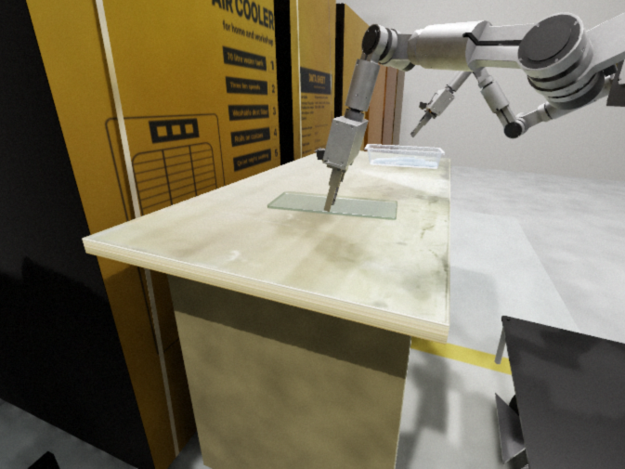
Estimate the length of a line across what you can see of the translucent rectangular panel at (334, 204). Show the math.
Actual span ~ 29.1 cm
Edge pixels: (273, 199), (397, 210)
Span in pixels = sqrt((397 - 273)**2 + (210 - 199)**2) = 124 px
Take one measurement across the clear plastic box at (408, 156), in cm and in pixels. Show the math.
Actual span ~ 26.5 cm
Edge pixels: (367, 154), (440, 158)
Span in pixels = sqrt((440 - 367)**2 + (158 - 154)**2) = 73 px
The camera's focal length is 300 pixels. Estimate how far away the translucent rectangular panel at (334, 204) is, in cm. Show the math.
Distance = focal length * actual span / span in pixels = 300 * 29.1 / 124 = 70.4 cm
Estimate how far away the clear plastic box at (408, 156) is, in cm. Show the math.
Distance = focal length * actual span / span in pixels = 300 * 26.5 / 73 = 108.9 cm
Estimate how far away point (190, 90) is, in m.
0.74
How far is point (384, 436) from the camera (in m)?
0.58
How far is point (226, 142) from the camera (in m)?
0.88
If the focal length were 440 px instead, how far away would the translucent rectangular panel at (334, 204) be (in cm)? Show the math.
Distance = focal length * actual span / span in pixels = 440 * 29.1 / 124 = 103.3 cm
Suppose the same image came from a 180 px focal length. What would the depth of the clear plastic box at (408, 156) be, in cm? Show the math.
Distance = focal length * actual span / span in pixels = 180 * 26.5 / 73 = 65.3 cm
